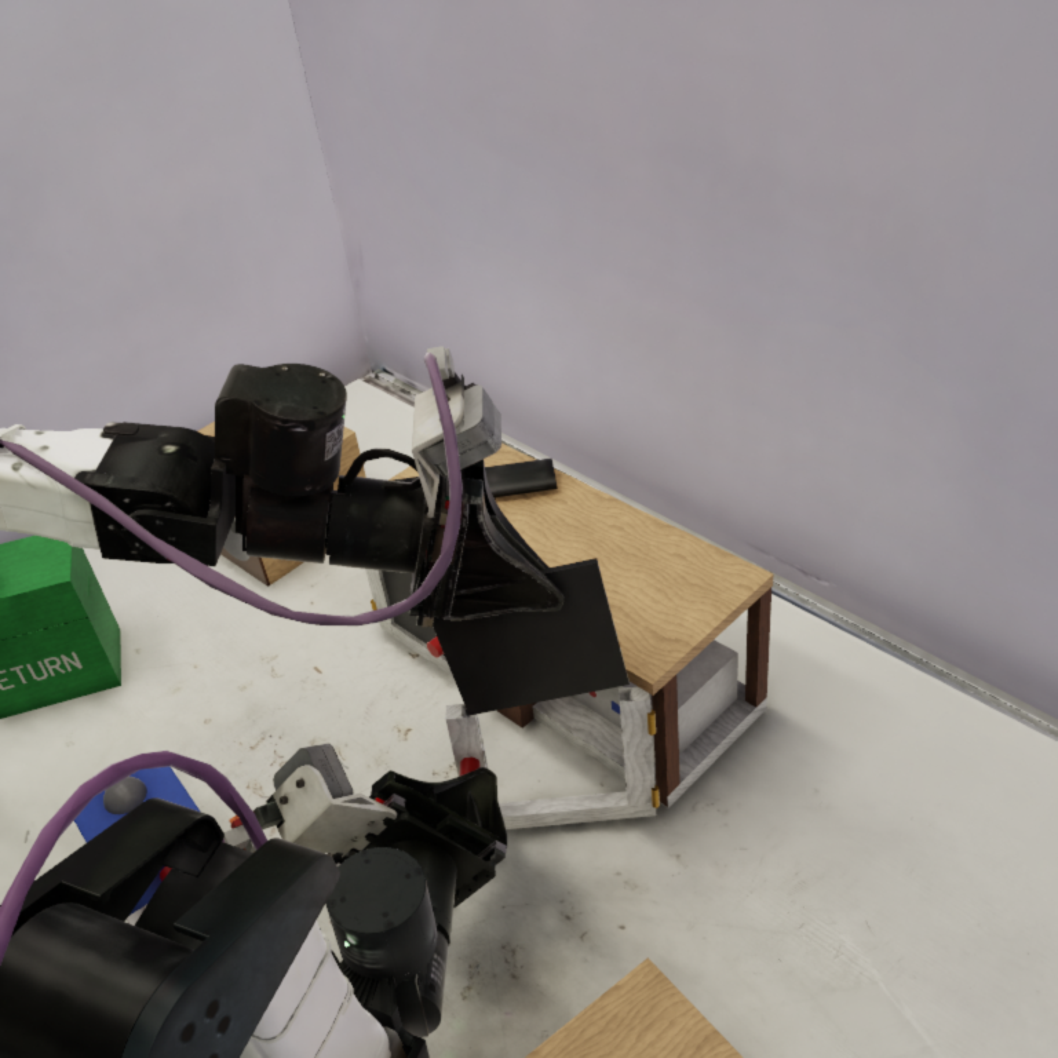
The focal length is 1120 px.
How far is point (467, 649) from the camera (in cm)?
78.0
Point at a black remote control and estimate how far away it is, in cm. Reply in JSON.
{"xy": [509, 481], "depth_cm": 98.9}
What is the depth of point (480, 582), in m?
0.725
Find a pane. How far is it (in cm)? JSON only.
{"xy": [495, 649], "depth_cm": 78.1}
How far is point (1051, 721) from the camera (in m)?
0.965
